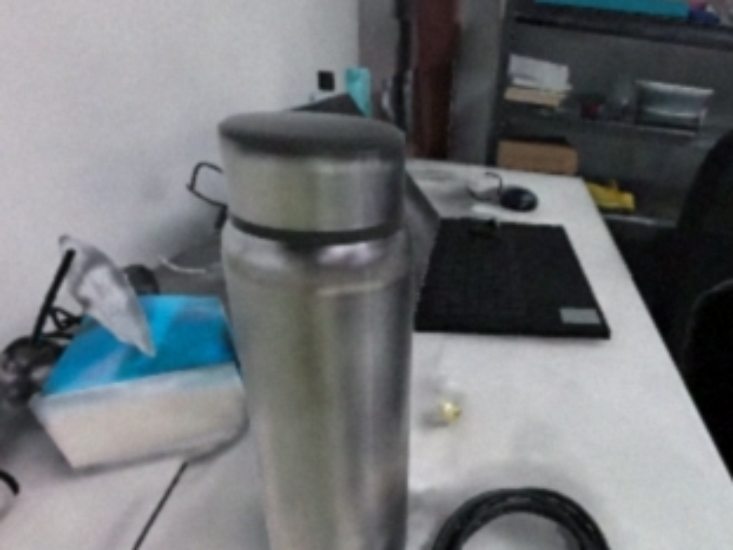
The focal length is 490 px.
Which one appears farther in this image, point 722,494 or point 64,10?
point 64,10

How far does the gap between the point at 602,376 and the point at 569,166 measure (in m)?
1.195

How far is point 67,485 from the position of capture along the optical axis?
382 mm

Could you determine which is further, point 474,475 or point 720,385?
point 720,385

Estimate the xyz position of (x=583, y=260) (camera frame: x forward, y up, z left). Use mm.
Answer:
(745, 21, -365)

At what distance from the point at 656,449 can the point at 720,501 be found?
0.203 ft

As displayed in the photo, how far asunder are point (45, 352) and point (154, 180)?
1.079 ft

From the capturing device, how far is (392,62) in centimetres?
154.2

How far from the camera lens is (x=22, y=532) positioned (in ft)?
1.142

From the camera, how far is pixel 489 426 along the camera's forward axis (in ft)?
1.313

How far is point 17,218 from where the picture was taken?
1.807 ft

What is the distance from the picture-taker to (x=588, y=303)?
57.8cm

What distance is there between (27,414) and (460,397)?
0.346 m

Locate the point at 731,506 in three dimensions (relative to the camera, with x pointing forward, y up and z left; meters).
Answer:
(0.297, -0.173, -0.274)

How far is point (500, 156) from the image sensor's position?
5.048ft

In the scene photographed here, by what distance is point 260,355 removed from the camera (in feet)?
0.710

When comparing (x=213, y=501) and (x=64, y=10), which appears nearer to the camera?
(x=213, y=501)

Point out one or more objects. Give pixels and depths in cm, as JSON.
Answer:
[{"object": "steel flask", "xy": [328, 237], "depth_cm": 19.2}]
